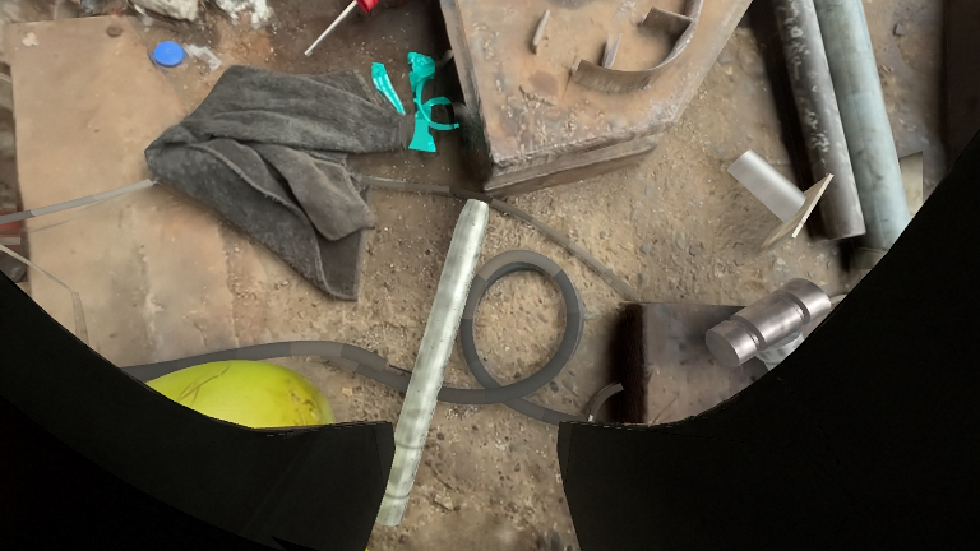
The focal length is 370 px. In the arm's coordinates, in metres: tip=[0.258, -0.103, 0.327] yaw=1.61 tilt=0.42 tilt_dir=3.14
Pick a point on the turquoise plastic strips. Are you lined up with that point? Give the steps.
Turquoise plastic strips: at (417, 63)
Spot straight below the gripper: (480, 326)
Gap right in the picture ≈ -0.070 m
Gap up in the picture ≈ 0.293 m
Picture right, in the arm's axes = (cos(yaw), sin(yaw)) = (cos(1.61), sin(1.61)) = (-0.039, 0.999)
Picture up, in the arm's axes = (-sin(yaw), cos(yaw)) = (-0.999, -0.039)
Move = gap right × picture right + gap up × picture up = -0.070 × (-0.039, 0.999) + 0.293 × (-0.999, -0.039) = (-0.290, -0.081) m
Goal = tip + move = (0.258, -0.103) + (-0.290, -0.081) = (-0.032, -0.184) m
Distance to move = √((-0.290)² + (-0.081)²) = 0.301 m
Lined up (within 0.02 m)? 0.301 ≥ 0.02, so no
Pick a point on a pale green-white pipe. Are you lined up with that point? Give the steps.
Pale green-white pipe: at (443, 341)
Spot straight below the gripper: (480, 326)
Gap right in the picture ≈ -0.037 m
Gap up in the picture ≈ -0.012 m
Picture right, in the arm's axes = (cos(yaw), sin(yaw)) = (cos(1.61), sin(1.61)) = (-0.039, 0.999)
Picture up, in the arm's axes = (-sin(yaw), cos(yaw)) = (-0.999, -0.039)
Move = gap right × picture right + gap up × picture up = -0.037 × (-0.039, 0.999) + (-0.012) × (-0.999, -0.039) = (0.013, -0.036) m
Goal = tip + move = (0.258, -0.103) + (0.013, -0.036) = (0.271, -0.139) m
Distance to move = √(0.013² + (-0.036)²) = 0.038 m
Lined up (within 0.02 m)? 0.038 ≥ 0.02, so no
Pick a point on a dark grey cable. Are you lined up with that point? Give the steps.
Dark grey cable: at (490, 393)
Spot straight below the gripper: (480, 326)
Gap right in the picture ≈ 0.010 m
Gap up in the picture ≈ -0.065 m
Picture right, in the arm's axes = (cos(yaw), sin(yaw)) = (cos(1.61), sin(1.61)) = (-0.039, 0.999)
Picture up, in the arm's axes = (-sin(yaw), cos(yaw)) = (-0.999, -0.039)
Move = gap right × picture right + gap up × picture up = 0.010 × (-0.039, 0.999) + (-0.065) × (-0.999, -0.039) = (0.065, 0.013) m
Goal = tip + move = (0.258, -0.103) + (0.065, 0.013) = (0.323, -0.090) m
Distance to move = √(0.065² + 0.013²) = 0.066 m
Lined up (within 0.02 m)? 0.066 ≥ 0.02, so no
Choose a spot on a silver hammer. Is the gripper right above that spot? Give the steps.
Silver hammer: at (743, 336)
Spot straight below the gripper: (480, 326)
Gap right in the picture ≈ 0.219 m
Gap up in the picture ≈ 0.000 m
Picture right, in the arm's axes = (cos(yaw), sin(yaw)) = (cos(1.61), sin(1.61)) = (-0.039, 0.999)
Picture up, in the arm's axes = (-sin(yaw), cos(yaw)) = (-0.999, -0.039)
Move = gap right × picture right + gap up × picture up = 0.219 × (-0.039, 0.999) + 0.000 × (-0.999, -0.039) = (-0.009, 0.219) m
Goal = tip + move = (0.258, -0.103) + (-0.009, 0.219) = (0.249, 0.116) m
Distance to move = √((-0.009)² + 0.219²) = 0.219 m
Lined up (within 0.02 m)? 0.219 ≥ 0.02, so no
